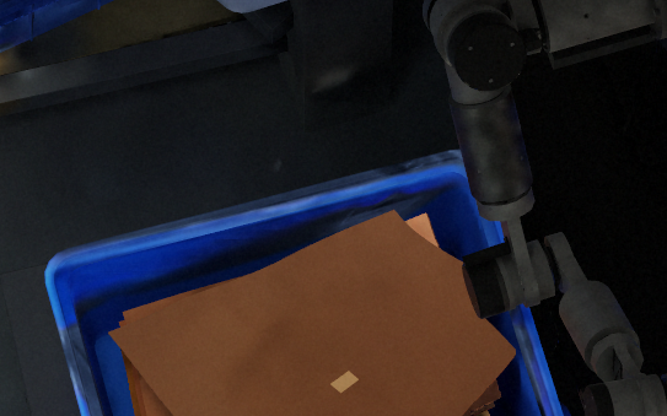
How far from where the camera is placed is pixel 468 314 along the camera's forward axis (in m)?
4.389

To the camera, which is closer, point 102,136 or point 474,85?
point 474,85

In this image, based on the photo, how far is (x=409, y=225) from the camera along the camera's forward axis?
444.6 centimetres

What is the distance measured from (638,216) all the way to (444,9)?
3.089ft

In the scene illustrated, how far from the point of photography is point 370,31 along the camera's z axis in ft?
16.348

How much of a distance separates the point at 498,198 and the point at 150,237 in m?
0.513

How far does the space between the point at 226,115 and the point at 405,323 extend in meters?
0.910

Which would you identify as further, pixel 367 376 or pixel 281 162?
pixel 281 162

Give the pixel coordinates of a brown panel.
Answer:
[359, 400]

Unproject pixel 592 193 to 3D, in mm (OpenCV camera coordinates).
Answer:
(319, -18, 4839)

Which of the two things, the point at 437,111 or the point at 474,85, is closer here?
the point at 474,85

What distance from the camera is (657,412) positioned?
391.5cm

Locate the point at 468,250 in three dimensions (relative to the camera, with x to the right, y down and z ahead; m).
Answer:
(0.157, 0.050, 4.563)

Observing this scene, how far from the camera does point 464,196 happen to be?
449.3cm

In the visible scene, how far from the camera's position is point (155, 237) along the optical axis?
14.524 feet

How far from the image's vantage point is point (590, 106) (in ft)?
16.019

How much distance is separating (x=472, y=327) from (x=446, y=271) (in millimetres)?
71

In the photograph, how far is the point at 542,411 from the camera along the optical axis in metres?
4.345
